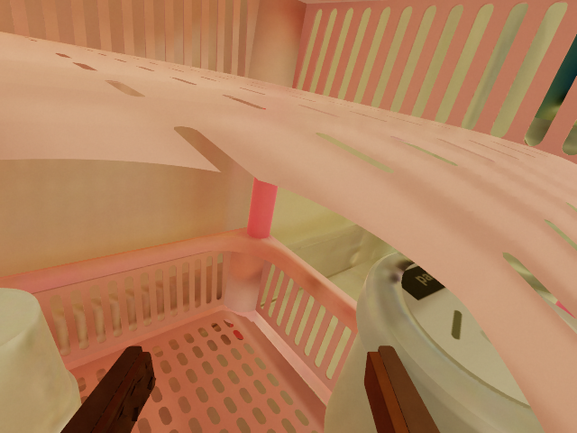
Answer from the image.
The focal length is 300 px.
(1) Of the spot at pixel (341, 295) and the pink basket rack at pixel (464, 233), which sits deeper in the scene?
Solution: spot at pixel (341, 295)
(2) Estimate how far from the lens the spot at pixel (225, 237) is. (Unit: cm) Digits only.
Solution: 32.1
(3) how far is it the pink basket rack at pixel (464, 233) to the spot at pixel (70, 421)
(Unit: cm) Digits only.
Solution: 8.3
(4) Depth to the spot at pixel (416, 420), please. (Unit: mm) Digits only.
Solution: 62
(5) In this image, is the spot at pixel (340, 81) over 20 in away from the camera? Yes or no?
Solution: No
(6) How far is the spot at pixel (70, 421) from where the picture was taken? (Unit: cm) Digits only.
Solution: 6.2
